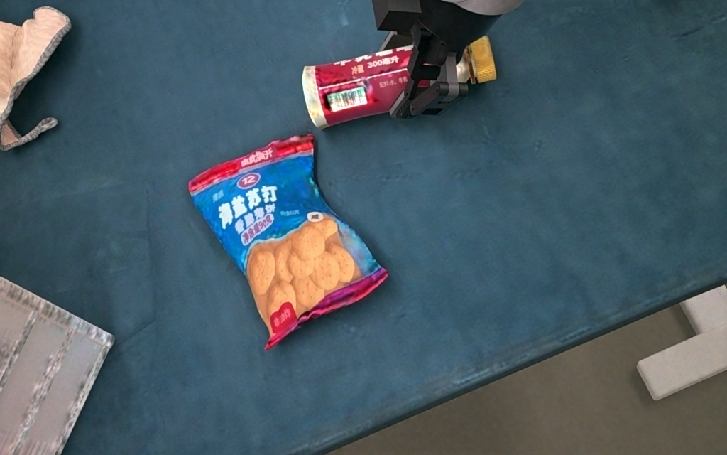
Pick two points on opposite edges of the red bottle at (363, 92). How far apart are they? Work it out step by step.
True size ~ 5.1 cm
Opposite edges: (356, 57), (368, 115)
Size in pixels = sqrt((368 - 356)**2 + (115 - 57)**2) = 59 px
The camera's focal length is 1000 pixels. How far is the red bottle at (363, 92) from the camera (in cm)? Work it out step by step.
Depth = focal length * true size / size in pixels = 1000 * 5.1 / 59 = 86.4 cm
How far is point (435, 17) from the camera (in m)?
0.749
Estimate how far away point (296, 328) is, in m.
0.824
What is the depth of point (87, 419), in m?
0.858
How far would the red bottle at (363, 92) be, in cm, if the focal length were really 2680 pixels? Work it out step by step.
Depth = focal length * true size / size in pixels = 2680 * 5.1 / 59 = 231.7 cm
